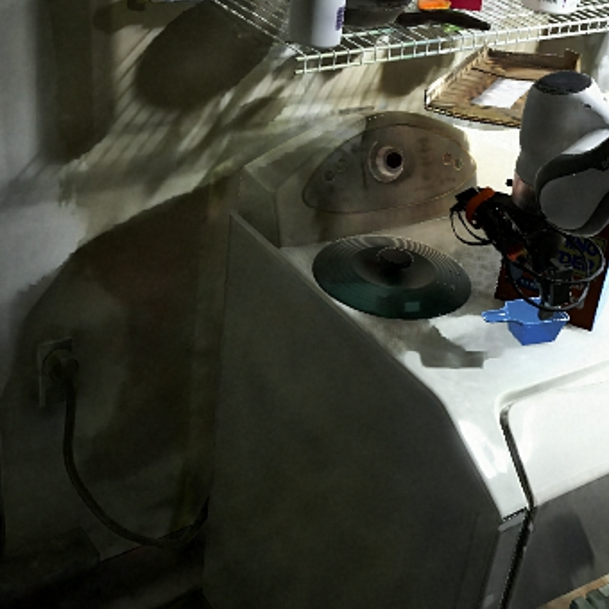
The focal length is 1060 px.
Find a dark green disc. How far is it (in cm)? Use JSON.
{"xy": [371, 262], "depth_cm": 162.1}
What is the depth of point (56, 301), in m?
1.825
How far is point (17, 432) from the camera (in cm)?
190.8
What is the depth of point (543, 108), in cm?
125.5
